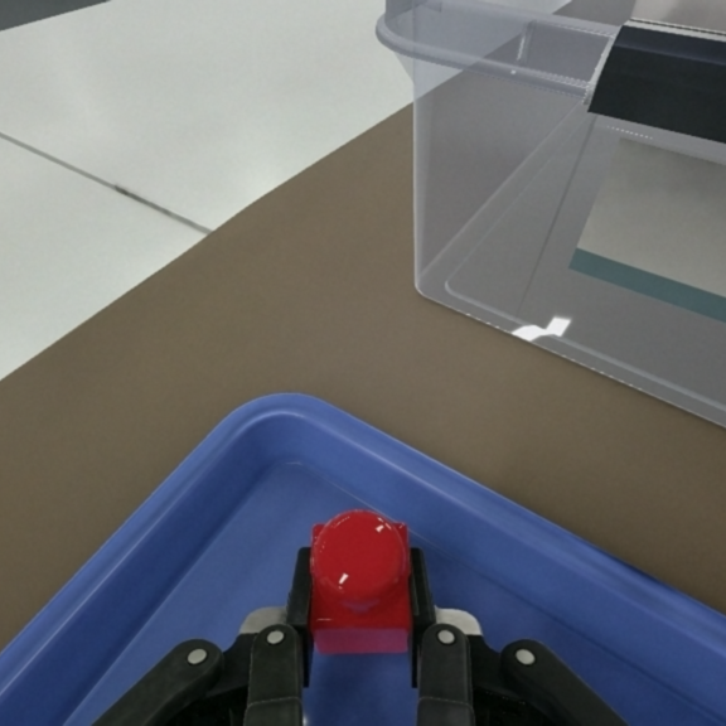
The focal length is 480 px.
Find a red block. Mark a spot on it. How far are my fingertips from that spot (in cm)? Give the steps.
Where the fingertips would meet: pixel (361, 571), depth ≈ 17.0 cm
Red block: pixel (348, 545), depth ≈ 13.7 cm
Ahead = object depth - fingertip depth = 13.7 - 17.0 = -3.3 cm
Right of the fingertips ≈ -0.3 cm
Down from the fingertips ≈ -2.2 cm
Distance = √(ahead² + right² + down²) = √((-3.3)² + (-0.3)² + (-2.2)²) = 4.0 cm
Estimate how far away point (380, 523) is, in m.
0.141
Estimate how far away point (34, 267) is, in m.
0.362
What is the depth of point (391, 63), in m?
0.612
